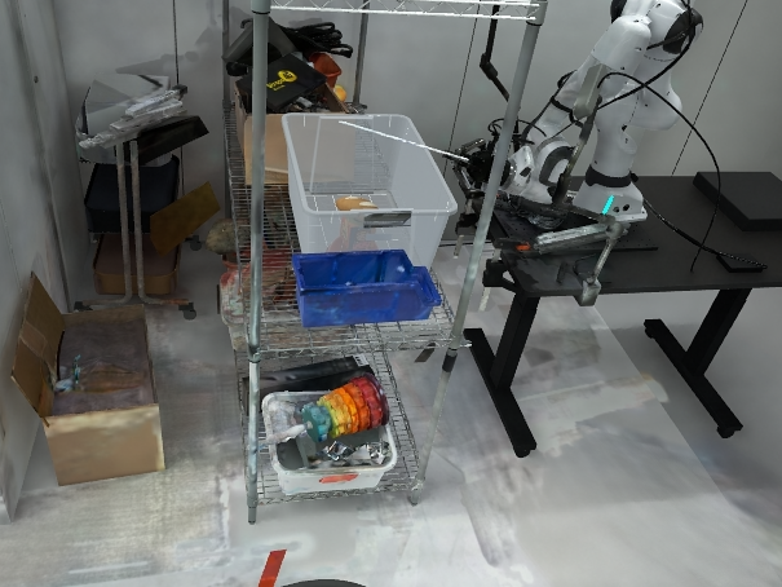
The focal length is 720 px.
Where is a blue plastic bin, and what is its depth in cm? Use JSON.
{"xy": [325, 298], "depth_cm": 169.9}
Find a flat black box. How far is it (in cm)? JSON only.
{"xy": [282, 79], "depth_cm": 227.5}
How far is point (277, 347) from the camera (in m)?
2.51
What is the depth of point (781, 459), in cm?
254.3
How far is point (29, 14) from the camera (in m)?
2.17
